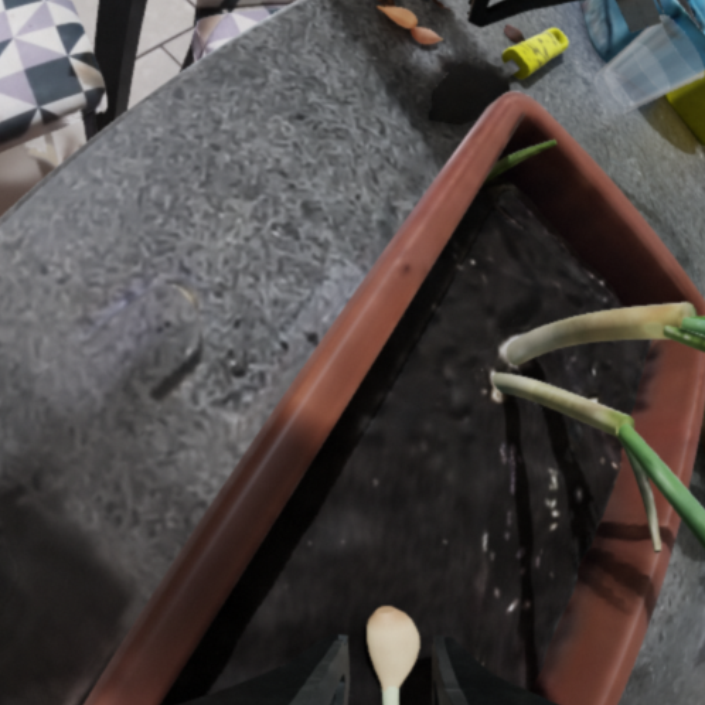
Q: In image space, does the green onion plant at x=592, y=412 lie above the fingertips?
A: yes
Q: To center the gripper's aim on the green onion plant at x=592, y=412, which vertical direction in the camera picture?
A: up
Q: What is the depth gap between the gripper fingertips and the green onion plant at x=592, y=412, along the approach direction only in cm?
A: approximately 0.9cm
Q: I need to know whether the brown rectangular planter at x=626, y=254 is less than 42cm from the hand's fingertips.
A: yes
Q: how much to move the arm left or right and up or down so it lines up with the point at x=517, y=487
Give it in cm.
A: 4.2cm to the right; 3.0cm up
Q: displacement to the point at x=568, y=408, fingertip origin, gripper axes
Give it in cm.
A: 4.8cm to the right; 6.4cm up; 1.9cm forward
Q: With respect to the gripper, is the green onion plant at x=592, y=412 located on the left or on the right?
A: right
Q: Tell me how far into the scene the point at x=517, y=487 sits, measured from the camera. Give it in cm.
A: approximately 16.7cm
